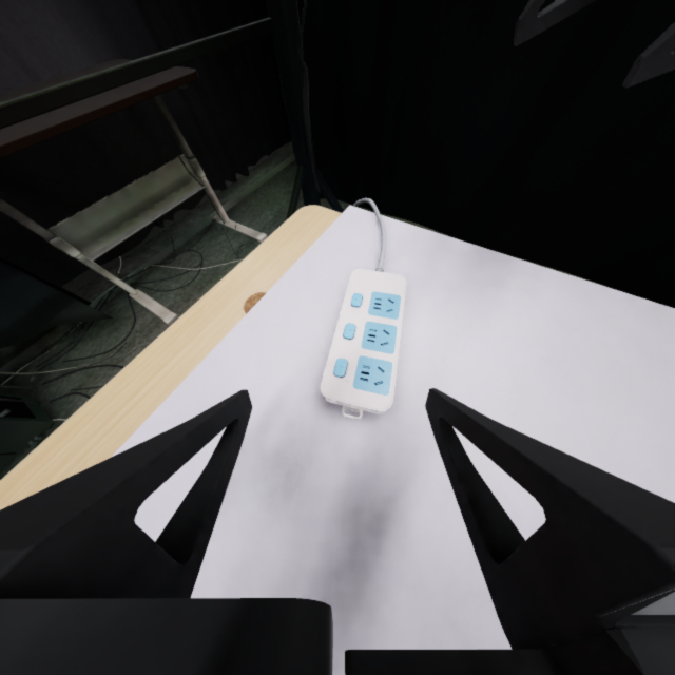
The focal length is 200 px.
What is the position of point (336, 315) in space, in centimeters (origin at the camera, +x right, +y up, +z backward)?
(-0.1, 2.8, -25.6)

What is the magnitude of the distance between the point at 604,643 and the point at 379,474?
154 mm

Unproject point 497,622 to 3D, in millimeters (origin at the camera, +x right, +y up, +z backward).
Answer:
(112, -200, -138)

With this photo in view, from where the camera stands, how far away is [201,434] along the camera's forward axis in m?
0.073

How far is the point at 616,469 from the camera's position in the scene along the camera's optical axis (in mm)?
172

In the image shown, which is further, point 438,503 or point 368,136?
point 368,136

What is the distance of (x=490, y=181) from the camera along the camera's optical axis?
922mm

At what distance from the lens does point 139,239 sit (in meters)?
1.246

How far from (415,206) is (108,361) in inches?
73.64

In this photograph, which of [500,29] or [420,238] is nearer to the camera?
[420,238]

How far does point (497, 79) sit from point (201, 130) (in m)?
1.608

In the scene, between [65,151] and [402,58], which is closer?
[402,58]

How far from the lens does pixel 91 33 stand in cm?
82.5

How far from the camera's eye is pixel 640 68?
0.383ft

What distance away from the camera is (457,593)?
145mm

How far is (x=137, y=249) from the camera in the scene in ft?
4.349

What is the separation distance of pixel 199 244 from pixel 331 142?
3.414 ft
